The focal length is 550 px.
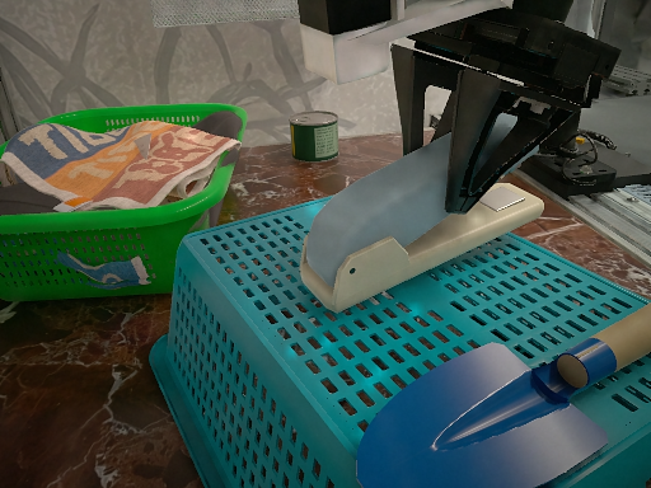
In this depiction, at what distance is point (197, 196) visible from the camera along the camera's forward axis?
18.18 inches

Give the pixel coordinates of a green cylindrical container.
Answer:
(323,128)

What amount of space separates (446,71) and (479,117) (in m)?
0.06

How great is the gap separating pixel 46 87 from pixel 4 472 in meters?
0.71

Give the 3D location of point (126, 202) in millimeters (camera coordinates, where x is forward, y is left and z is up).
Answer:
(463, 168, 35)

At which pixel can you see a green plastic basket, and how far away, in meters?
(158,231), 0.465 meters

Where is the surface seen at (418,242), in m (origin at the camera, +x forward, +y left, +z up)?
(0.311, -0.053, 0.001)

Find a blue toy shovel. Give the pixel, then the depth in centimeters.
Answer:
[440, 440], 20.6 centimeters

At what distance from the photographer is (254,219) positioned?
1.317 feet

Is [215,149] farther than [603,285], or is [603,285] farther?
[215,149]

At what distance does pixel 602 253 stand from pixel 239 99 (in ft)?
2.09

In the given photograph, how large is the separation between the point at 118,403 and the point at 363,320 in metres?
0.21

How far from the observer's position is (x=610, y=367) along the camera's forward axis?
23.3 cm

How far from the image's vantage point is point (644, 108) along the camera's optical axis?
1.01 m

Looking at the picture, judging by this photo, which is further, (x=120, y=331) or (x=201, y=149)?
(x=201, y=149)

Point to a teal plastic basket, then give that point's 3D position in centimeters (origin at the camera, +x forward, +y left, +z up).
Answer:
(198,271), at (34.4, 7.9, -1.7)

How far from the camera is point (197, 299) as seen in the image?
1.130ft

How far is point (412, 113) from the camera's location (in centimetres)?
29.9

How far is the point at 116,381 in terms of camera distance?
0.41 m

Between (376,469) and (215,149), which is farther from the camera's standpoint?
(215,149)

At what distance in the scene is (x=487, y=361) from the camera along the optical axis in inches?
9.45
